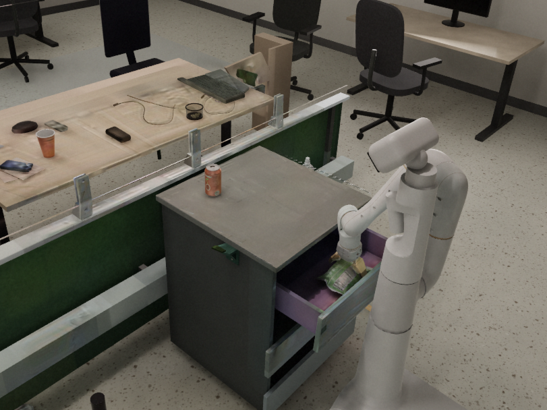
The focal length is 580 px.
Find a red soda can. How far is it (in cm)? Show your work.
Location: (214, 189)
Endpoints: (212, 163), (212, 196)
Apparent size = 196 - 163 = 33 px
True size ≈ 13.0 cm
Depth = focal length · true size / apparent size = 580 · 13.0 / 33 = 228.5 cm
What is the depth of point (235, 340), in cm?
235.0
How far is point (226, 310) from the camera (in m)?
2.315
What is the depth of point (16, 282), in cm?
217.7
